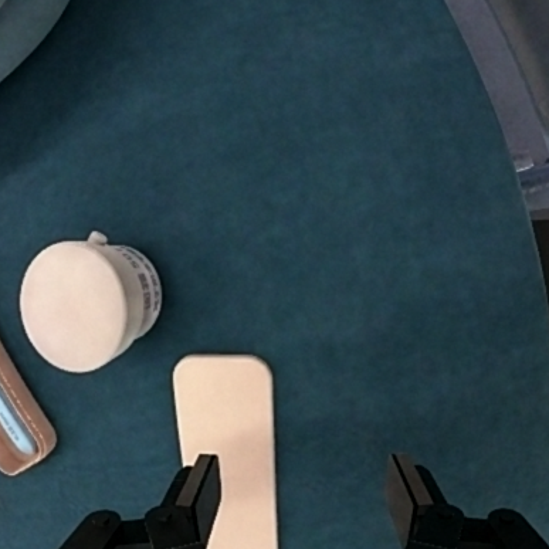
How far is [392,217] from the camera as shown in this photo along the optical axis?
7.31 inches

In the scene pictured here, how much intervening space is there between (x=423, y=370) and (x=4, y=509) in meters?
0.305

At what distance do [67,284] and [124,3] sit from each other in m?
0.162

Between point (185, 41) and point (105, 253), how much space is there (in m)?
0.119

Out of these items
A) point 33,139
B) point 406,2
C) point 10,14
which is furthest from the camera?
point 33,139

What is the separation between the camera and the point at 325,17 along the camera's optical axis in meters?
0.180

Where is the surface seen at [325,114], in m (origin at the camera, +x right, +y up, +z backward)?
(0.023, 0.077, -0.184)

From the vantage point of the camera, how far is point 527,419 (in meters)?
0.187

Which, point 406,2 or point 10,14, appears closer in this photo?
point 10,14

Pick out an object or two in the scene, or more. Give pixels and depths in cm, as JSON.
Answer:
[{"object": "light blue toothbrush", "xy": [6, 416], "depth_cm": 19.9}]

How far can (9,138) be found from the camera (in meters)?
0.197

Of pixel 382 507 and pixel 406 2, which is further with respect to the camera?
pixel 382 507

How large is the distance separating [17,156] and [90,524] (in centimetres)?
19.9

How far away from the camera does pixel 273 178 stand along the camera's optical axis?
18.9 cm

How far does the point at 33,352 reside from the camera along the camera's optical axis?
0.675ft

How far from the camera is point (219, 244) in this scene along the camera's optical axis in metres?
0.193

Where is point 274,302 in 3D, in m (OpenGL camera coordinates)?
(0.000, -0.013, -0.193)

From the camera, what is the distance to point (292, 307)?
19.3 cm
